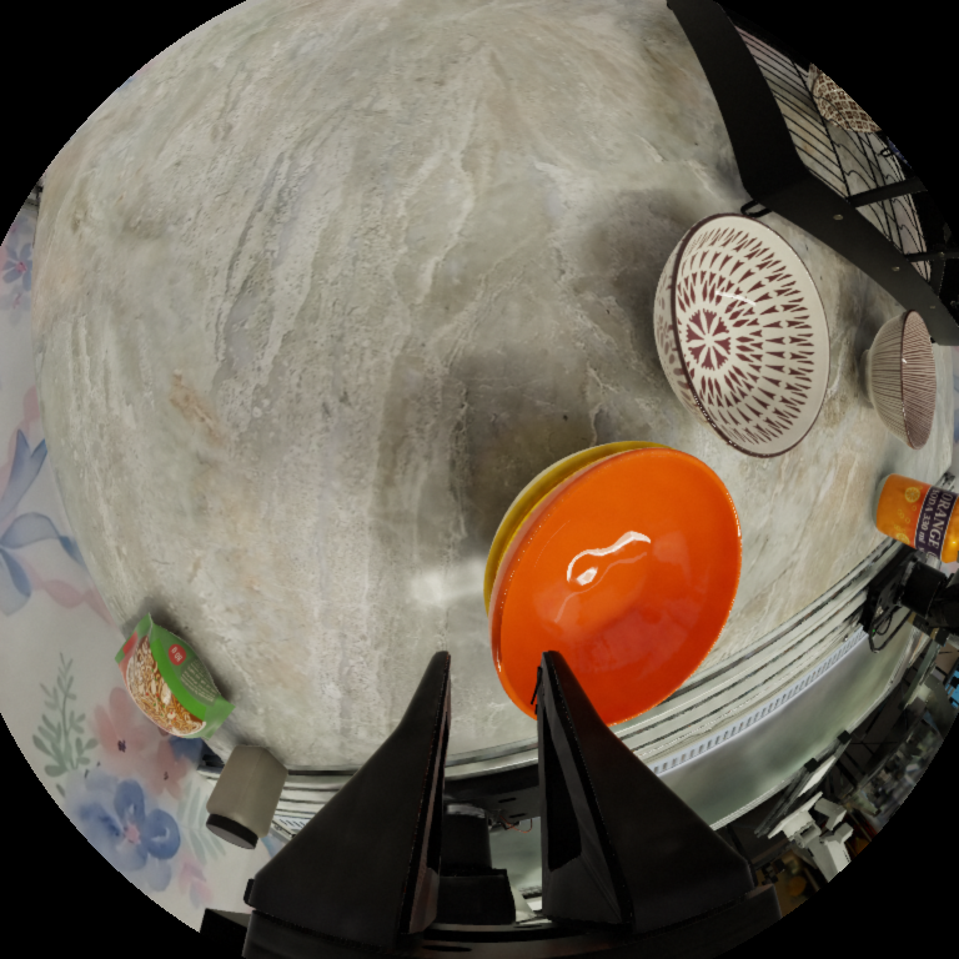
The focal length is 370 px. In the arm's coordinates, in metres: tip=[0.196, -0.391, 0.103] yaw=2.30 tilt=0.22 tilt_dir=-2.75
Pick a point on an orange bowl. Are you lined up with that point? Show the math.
Orange bowl: at (653, 547)
Spot straight below the gripper: (492, 643)
Gap right in the image ~ 0.083 m
Gap up in the image ~ 0.008 m
Image right, in the arm's axes = (cos(yaw), sin(yaw)) = (cos(2.30), sin(2.30)) = (-0.666, 0.746)
Image up, in the arm's axes = (-sin(yaw), cos(yaw)) = (-0.746, -0.666)
Move = gap right * image right + gap up * image up = 0.083 * (-0.666, 0.746) + 0.008 * (-0.746, -0.666) = (-0.061, 0.057) m
Target = tip + move = (0.196, -0.391) + (-0.061, 0.057) = (0.135, -0.334) m
Distance to move = sqrt((-0.061)**2 + 0.057**2) = 0.083 m
Lined up (within 0.02 m)? 0.083 >= 0.02, so no
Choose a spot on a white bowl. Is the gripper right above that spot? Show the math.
White bowl: at (729, 295)
Spot straight below the gripper: (492, 643)
Gap right in the image ~ 0.133 m
Gap up in the image ~ 0.143 m
Image right, in the arm's axes = (cos(yaw), sin(yaw)) = (cos(2.30), sin(2.30)) = (-0.666, 0.746)
Image up, in the arm's axes = (-sin(yaw), cos(yaw)) = (-0.746, -0.666)
Move = gap right * image right + gap up * image up = 0.133 * (-0.666, 0.746) + 0.143 * (-0.746, -0.666) = (-0.195, 0.004) m
Target = tip + move = (0.196, -0.391) + (-0.195, 0.004) = (0.001, -0.387) m
Distance to move = sqrt((-0.195)**2 + 0.004**2) = 0.195 m
Lined up (within 0.02 m)? 0.195 >= 0.02, so no
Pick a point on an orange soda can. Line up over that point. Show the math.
Orange soda can: at (890, 496)
Spot straight below the gripper: (492, 643)
Gap right in the image ~ 0.394 m
Gap up in the image ~ 0.030 m
Image right, in the arm's axes = (cos(yaw), sin(yaw)) = (cos(2.30), sin(2.30)) = (-0.666, 0.746)
Image up, in the arm's axes = (-sin(yaw), cos(yaw)) = (-0.746, -0.666)
Move = gap right * image right + gap up * image up = 0.394 * (-0.666, 0.746) + 0.030 * (-0.746, -0.666) = (-0.285, 0.274) m
Target = tip + move = (0.196, -0.391) + (-0.285, 0.274) = (-0.089, -0.117) m
Distance to move = sqrt((-0.285)**2 + 0.274**2) = 0.395 m
Lined up before the move (within 0.02 m)? 0.395 >= 0.02, so no
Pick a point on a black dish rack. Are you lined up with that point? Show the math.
Black dish rack: at (762, 176)
Spot straight below the gripper: (492, 643)
Gap right in the image ~ 0.151 m
Gap up in the image ~ 0.222 m
Image right, in the arm's axes = (cos(yaw), sin(yaw)) = (cos(2.30), sin(2.30)) = (-0.666, 0.746)
Image up, in the arm's axes = (-sin(yaw), cos(yaw)) = (-0.746, -0.666)
Move = gap right * image right + gap up * image up = 0.151 * (-0.666, 0.746) + 0.222 * (-0.746, -0.666) = (-0.266, -0.035) m
Target = tip + move = (0.196, -0.391) + (-0.266, -0.035) = (-0.070, -0.426) m
Distance to move = sqrt((-0.266)**2 + (-0.035)**2) = 0.268 m
Lined up (within 0.02 m)? 0.268 >= 0.02, so no
